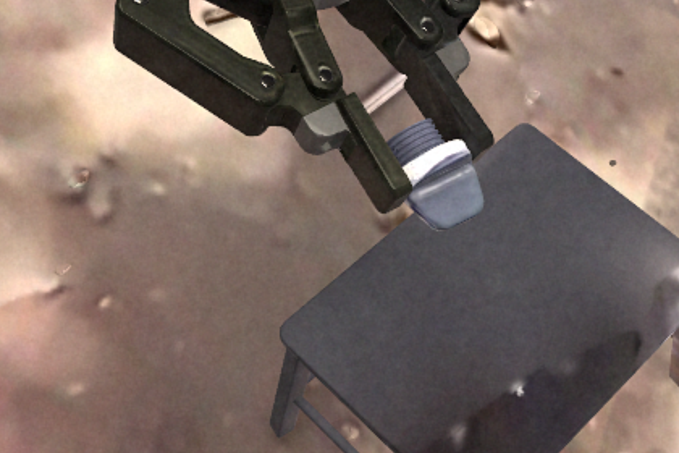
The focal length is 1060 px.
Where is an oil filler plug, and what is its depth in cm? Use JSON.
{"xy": [450, 196], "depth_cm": 35.1}
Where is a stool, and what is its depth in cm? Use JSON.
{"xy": [422, 361], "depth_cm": 70.4}
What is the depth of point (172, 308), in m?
0.926
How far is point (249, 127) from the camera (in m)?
0.342
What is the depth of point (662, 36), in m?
1.133
